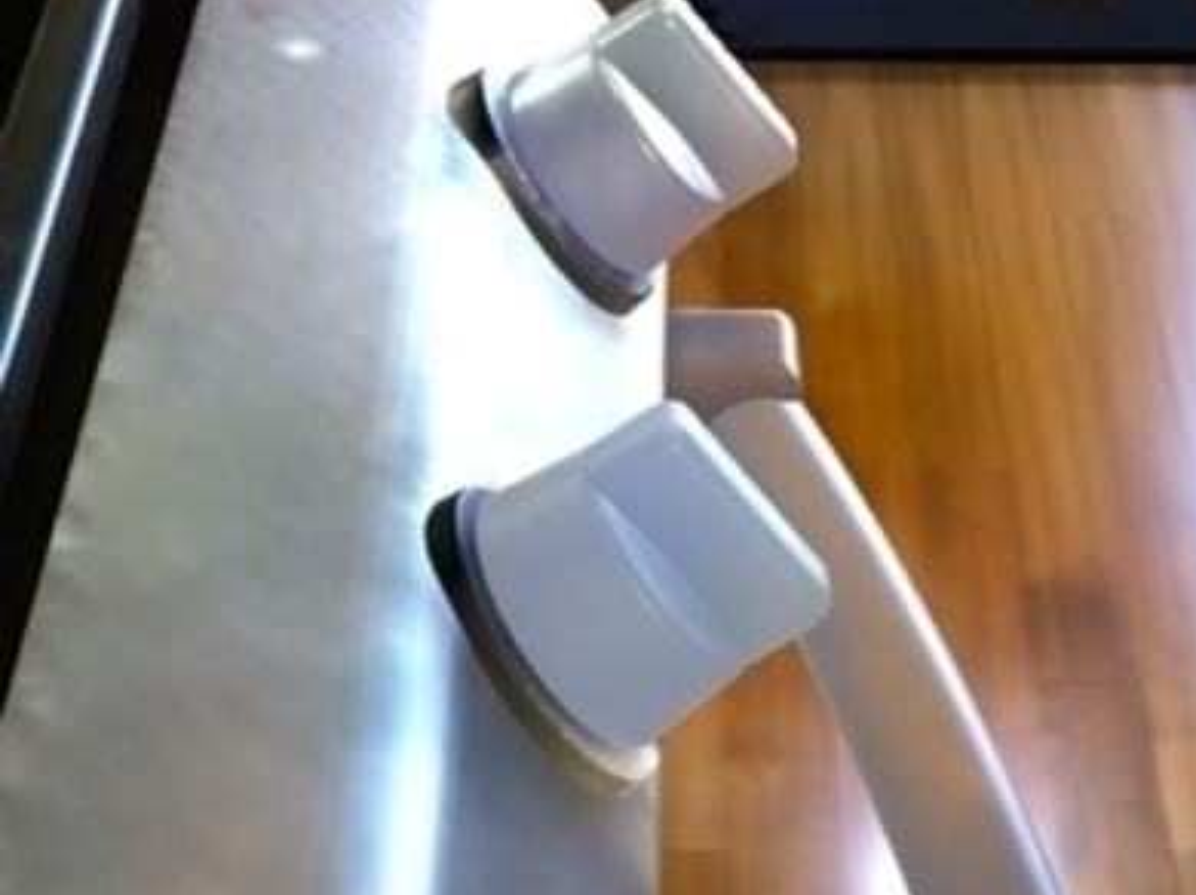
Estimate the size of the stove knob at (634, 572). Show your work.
Actual size ≈ 4.0 cm
Edges: (524, 653), (754, 487)
Size in pixels = √((754 - 524)² + (653 - 487)²) = 284 px
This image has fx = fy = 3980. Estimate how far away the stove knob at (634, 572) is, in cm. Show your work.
Distance from the camera = focal length × actual size / size in pixels = 3980 × 4.0 / 284 = 56.1 cm
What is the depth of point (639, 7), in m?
0.685
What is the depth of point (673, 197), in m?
0.680
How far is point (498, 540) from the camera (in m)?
0.561
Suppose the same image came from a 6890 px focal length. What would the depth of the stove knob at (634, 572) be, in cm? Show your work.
Distance from the camera = focal length × actual size / size in pixels = 6890 × 4.0 / 284 = 97.0 cm
